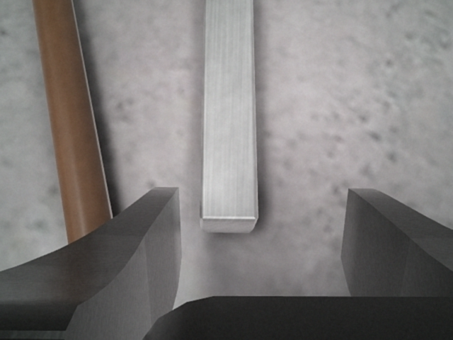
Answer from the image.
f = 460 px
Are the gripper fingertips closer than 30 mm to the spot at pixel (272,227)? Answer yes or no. No
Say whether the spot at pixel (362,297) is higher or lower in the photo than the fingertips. Lower
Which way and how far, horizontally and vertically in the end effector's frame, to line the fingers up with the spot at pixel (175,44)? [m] Left by 0.029 m / up by 0.035 m
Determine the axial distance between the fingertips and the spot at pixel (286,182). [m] About 0.046 m
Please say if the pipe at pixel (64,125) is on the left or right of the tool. Left
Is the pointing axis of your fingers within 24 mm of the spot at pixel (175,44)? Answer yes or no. No
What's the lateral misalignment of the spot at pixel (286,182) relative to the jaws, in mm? Right by 12 mm
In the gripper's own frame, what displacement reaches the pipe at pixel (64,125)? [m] Left by 0.063 m / up by 0.014 m / forward by 0.043 m
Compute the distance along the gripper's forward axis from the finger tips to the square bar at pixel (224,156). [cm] About 3.3 cm
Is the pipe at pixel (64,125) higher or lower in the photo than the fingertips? Higher
